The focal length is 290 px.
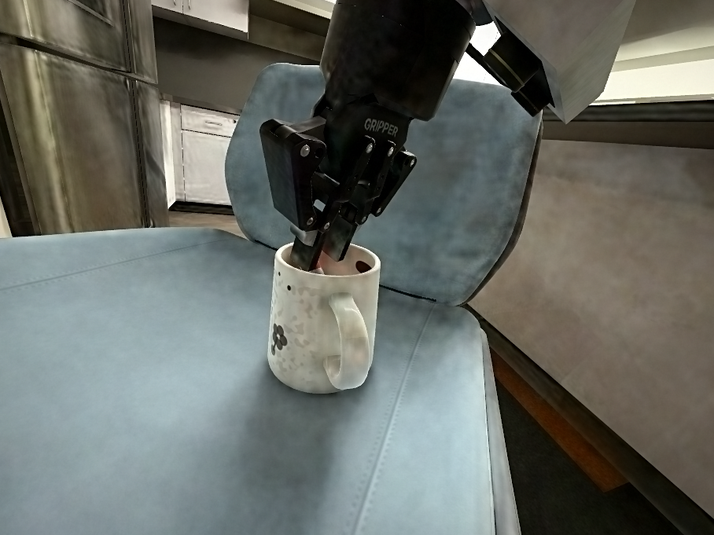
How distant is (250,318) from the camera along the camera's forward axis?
0.32 metres

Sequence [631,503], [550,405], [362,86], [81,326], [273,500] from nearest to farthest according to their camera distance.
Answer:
[362,86], [273,500], [81,326], [631,503], [550,405]

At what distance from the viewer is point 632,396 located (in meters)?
0.84

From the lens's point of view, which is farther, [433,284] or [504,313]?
[504,313]

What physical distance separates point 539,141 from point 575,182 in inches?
32.94

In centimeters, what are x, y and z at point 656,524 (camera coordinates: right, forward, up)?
(79.7, 77.1, -67.8)

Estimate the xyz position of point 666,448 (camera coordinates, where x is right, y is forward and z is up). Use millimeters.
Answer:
(836, 775, -486)

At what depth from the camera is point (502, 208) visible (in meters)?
0.34

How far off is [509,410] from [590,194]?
802 millimetres

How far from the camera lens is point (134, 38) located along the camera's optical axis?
104.4 centimetres

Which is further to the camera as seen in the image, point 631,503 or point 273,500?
point 631,503

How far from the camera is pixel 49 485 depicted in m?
0.16

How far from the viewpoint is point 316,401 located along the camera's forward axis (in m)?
0.23

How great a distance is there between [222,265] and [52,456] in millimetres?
253

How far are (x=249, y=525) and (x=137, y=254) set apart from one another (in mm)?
333

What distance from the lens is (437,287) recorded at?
1.362 feet

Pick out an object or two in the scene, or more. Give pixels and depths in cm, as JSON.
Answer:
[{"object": "white mug", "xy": [319, 309], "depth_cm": 21.0}]

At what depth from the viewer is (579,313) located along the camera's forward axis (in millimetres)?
977
